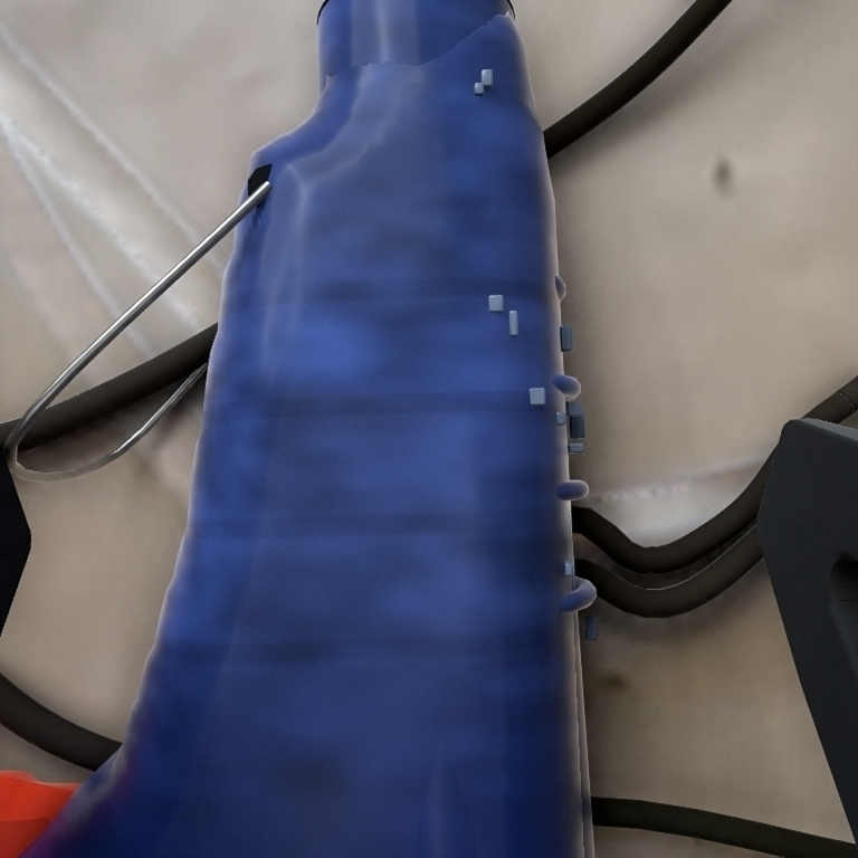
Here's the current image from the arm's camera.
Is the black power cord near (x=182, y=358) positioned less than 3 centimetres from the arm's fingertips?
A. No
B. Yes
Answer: A. No
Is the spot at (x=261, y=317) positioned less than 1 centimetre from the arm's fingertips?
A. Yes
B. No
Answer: B. No
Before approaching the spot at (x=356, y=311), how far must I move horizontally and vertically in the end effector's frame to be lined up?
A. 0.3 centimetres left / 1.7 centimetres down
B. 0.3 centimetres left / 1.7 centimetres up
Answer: B. 0.3 centimetres left / 1.7 centimetres up
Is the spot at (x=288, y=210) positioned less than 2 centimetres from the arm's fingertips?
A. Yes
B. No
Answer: B. No
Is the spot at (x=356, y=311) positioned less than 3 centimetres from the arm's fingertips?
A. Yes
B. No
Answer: A. Yes
